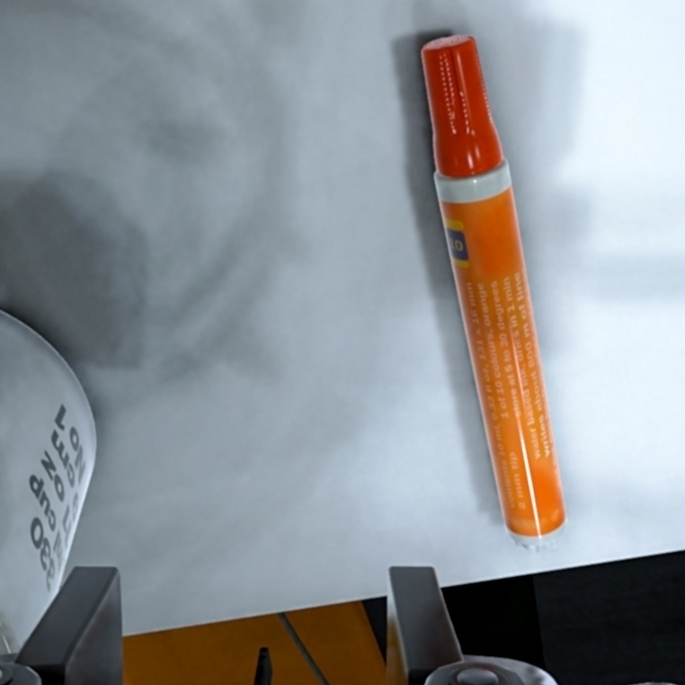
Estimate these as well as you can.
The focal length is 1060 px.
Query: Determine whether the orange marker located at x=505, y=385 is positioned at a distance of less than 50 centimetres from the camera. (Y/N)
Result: Y
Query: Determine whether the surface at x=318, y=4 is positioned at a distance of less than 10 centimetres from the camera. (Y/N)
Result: N
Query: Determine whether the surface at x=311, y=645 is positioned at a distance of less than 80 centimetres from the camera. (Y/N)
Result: N
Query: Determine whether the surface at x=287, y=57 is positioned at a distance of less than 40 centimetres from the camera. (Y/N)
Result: Y
